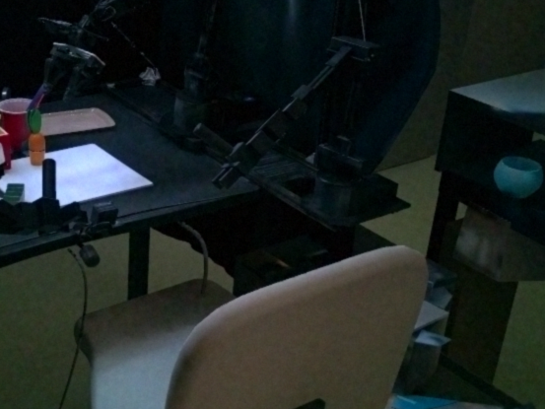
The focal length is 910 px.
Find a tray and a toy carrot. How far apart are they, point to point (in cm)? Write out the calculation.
Tray: pixel (47, 127), depth ≈ 240.0 cm
Toy carrot: pixel (35, 145), depth ≈ 214.1 cm
Difference across the image ≈ 7.0 cm
Depth difference = 240.0 - 214.1 = 25.9 cm
Total distance = sqrt(difference across the image^2 + depth difference^2) = sqrt(7.0^2 + 25.9^2) = 26.8 cm
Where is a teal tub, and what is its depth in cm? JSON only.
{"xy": [519, 177], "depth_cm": 210.0}
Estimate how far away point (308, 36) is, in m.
2.162
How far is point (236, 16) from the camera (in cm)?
244.7
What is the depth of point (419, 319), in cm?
204.3
